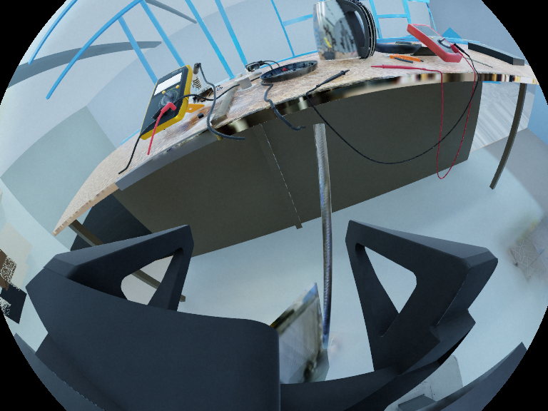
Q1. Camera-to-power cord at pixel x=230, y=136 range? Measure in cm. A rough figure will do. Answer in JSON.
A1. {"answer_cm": 35}

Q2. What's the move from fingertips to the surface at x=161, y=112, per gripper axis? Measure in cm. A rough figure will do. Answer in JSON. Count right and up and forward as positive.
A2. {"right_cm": -25, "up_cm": 9, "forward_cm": 33}

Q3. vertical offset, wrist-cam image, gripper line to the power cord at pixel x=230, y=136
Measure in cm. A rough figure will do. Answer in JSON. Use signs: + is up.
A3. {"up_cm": 3}

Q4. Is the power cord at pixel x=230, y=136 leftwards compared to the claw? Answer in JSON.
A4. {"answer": true}

